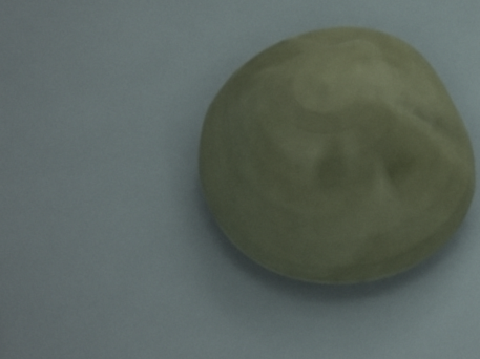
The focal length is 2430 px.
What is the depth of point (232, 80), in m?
0.541
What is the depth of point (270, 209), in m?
0.525
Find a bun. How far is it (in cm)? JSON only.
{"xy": [305, 112], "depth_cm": 51.7}
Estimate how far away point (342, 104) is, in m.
0.517
